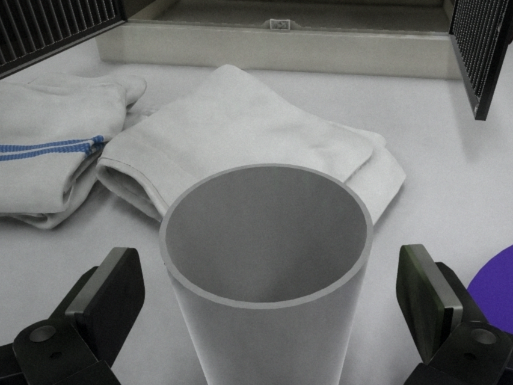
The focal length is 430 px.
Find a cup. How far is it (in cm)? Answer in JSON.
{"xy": [290, 267], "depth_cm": 18.7}
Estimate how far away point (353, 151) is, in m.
0.31
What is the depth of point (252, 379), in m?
0.14
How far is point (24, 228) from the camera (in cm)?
30.1
